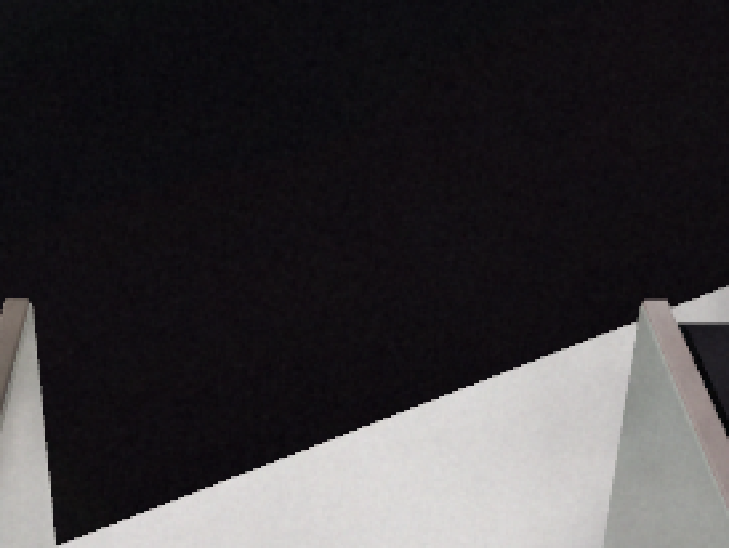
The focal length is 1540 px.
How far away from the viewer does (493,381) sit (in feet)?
1.340

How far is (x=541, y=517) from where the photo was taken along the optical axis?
383 mm

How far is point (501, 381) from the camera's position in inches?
16.05

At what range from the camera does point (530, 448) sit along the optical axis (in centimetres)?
39.4

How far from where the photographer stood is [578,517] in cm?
38.0

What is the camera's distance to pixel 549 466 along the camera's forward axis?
390 mm

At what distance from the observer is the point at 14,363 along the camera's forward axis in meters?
0.085

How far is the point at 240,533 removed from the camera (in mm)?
406
